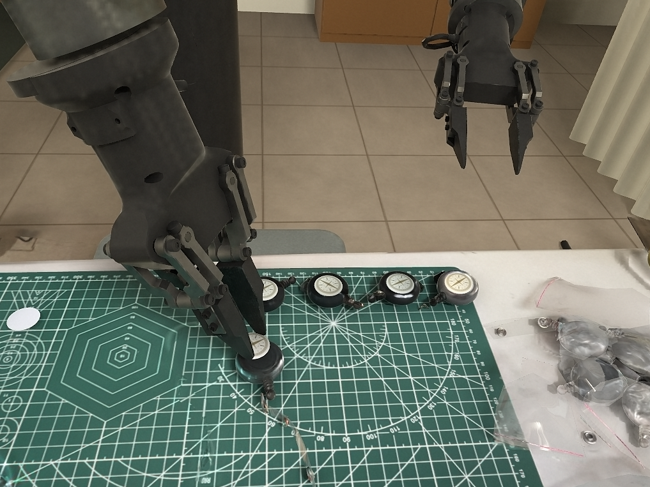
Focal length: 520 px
Assess if the round black keychain at (328, 283) is at a larger distance from the camera than the clear zip bag at (536, 410). (yes/no)

yes

What distance separates the point at (507, 288) from the camera? Measure in inches. Tell me briefly.

Somewhere near 17.4 in.

From the camera's point of view, which is nearer: the point at (494, 283) or the point at (461, 450)? Tell me briefly.

The point at (461, 450) sits closer.

Camera distance of the point at (480, 175)? Measure in inches. Tell me briefly.

Maybe 77.2 in.

Find the real distance, not the image one, between the point at (340, 145) and the round black keychain at (328, 283). Measure in inches. Tell me briefly.

Around 67.2 in.

Guess how far the point at (140, 152) is from the lens. Measure in inches. Tell me briefly.

Close to 9.4 in.

